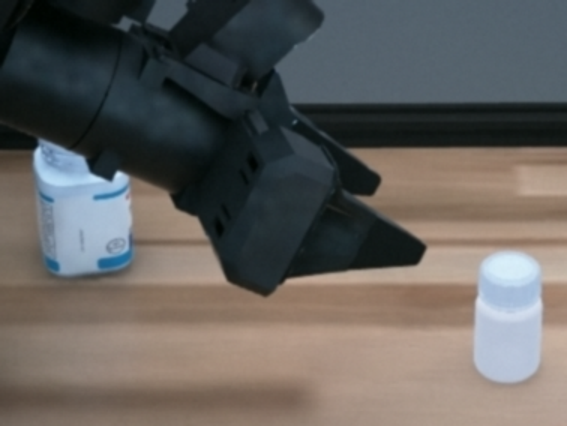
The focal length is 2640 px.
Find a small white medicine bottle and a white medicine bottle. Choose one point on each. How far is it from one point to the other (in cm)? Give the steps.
Small white medicine bottle: pixel (515, 359), depth: about 134.4 cm
White medicine bottle: pixel (80, 225), depth: about 140.8 cm
Offset in the image plane: about 23.9 cm
Depth offset = 140.8 - 134.4 = 6.4 cm
Distance = sqrt(offset in the image plane^2 + depth offset^2) = sqrt(23.9^2 + 6.4^2) = 24.7 cm
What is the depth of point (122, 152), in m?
1.124
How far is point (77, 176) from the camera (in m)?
1.395
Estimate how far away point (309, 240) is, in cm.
112.8
